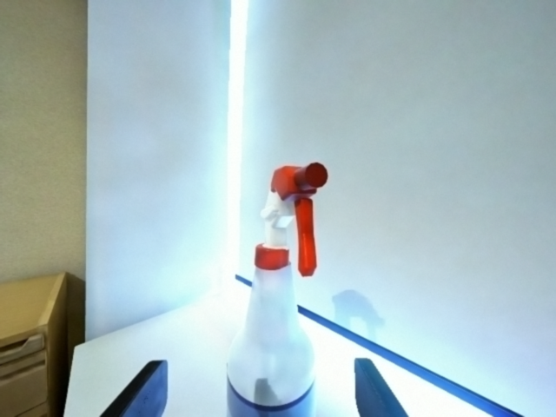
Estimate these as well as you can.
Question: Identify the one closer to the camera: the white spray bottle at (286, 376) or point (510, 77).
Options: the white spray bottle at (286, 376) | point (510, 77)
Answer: the white spray bottle at (286, 376)

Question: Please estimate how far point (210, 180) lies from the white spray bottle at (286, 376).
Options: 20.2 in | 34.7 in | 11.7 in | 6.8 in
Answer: 20.2 in

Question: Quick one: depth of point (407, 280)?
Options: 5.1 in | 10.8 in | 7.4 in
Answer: 10.8 in

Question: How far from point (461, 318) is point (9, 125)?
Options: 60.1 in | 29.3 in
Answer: 60.1 in

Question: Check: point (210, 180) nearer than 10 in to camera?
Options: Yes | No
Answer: No

